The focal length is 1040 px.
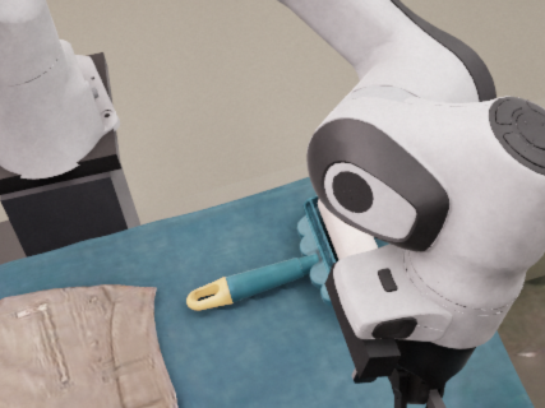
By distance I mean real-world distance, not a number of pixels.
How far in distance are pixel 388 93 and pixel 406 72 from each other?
3.5 centimetres

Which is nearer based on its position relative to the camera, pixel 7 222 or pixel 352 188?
pixel 352 188

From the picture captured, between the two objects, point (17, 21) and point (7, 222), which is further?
point (7, 222)

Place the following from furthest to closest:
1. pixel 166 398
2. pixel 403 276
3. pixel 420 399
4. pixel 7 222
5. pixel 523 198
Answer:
pixel 7 222
pixel 166 398
pixel 420 399
pixel 403 276
pixel 523 198

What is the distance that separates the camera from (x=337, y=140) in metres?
0.700

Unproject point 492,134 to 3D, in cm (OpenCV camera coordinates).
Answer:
(14.0, -4.4, 65.9)

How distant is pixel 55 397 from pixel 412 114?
22.77 inches

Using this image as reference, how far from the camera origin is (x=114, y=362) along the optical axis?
1.116 meters

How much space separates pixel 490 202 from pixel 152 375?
0.540 m

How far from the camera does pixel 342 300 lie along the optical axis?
75.2 cm

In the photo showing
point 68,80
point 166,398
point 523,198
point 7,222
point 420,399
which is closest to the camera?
point 523,198

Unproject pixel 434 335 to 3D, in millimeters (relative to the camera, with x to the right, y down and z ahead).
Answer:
(117, 95, 746)

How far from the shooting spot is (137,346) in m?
1.127

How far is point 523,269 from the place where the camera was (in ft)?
2.326

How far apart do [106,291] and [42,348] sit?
3.76 inches

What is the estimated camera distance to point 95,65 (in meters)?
1.414

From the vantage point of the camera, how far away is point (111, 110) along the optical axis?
1346 millimetres

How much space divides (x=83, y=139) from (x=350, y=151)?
668 millimetres

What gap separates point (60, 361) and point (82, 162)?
0.280m

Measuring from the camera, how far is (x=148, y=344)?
44.39 inches

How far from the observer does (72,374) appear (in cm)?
111.4

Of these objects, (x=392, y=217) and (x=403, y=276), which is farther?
(x=403, y=276)

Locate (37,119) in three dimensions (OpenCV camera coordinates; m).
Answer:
(-0.279, -0.101, 1.239)
